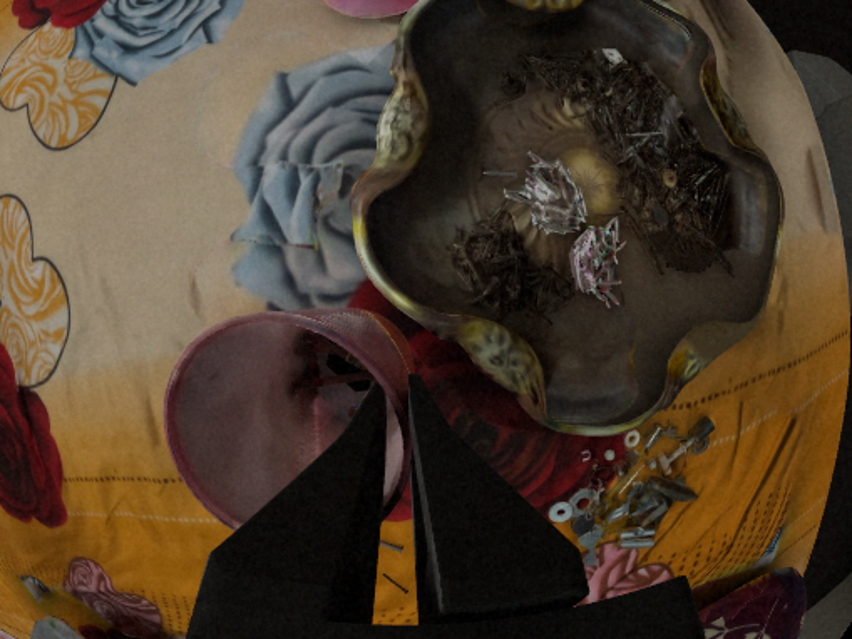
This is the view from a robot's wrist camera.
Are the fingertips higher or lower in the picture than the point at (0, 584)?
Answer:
higher
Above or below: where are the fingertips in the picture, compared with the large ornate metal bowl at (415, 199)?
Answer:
below
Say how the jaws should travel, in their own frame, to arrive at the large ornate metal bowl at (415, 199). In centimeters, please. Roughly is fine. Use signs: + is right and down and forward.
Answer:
[1, -1, 17]
